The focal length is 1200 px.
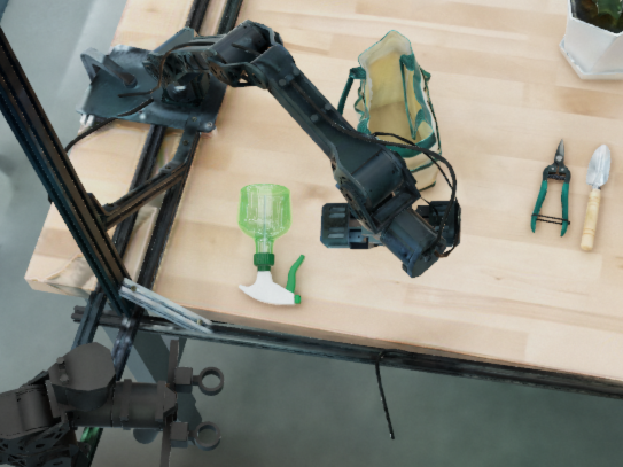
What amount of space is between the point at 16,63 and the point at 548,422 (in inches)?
61.81

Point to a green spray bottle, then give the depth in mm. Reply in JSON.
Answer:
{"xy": [263, 215], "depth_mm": 1720}

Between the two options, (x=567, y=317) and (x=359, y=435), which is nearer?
(x=567, y=317)

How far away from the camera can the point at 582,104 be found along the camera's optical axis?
1.843 m

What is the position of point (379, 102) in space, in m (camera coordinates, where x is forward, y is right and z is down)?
(1.873, 0.106, -0.204)

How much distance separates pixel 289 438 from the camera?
8.288 feet

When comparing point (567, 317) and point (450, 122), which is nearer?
point (567, 317)

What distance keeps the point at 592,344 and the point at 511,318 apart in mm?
118

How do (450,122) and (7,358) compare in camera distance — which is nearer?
(450,122)

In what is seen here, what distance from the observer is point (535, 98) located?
185.8 centimetres

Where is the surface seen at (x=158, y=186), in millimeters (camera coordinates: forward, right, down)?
(1740, -219, -68)

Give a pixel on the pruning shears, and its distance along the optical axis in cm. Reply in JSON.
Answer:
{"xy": [558, 156], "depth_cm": 179.2}

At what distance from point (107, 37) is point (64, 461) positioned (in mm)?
1780

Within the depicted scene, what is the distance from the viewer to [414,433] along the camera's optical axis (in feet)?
8.216

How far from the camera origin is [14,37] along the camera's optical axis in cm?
311.8

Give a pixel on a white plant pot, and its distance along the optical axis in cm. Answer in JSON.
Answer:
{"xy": [602, 36], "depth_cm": 174.8}

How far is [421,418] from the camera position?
8.261 feet

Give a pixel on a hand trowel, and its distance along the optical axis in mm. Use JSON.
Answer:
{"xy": [600, 171], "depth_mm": 1782}

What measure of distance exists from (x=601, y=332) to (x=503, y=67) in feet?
1.549

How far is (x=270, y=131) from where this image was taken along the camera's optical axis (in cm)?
188.1

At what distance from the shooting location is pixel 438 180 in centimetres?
180.7
